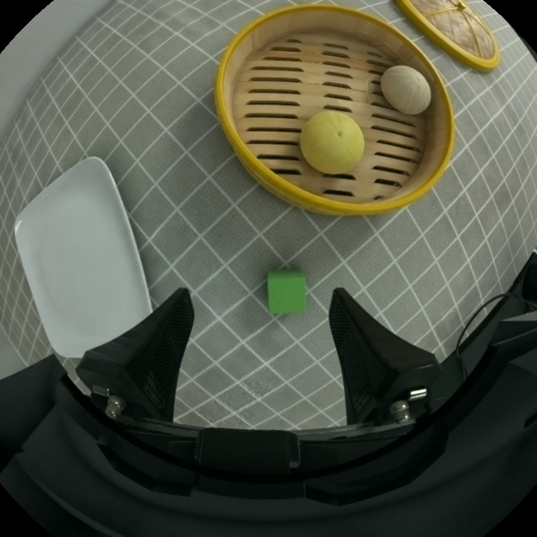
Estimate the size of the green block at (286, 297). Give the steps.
Physical size ≈ 4.3 cm
Edges: (285, 269), (287, 313)
Apparent size = √((287 − 285)² + (313 − 269)²) = 44 px
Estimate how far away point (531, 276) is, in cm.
21.7
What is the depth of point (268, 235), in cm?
23.3
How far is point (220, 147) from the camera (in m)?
0.21
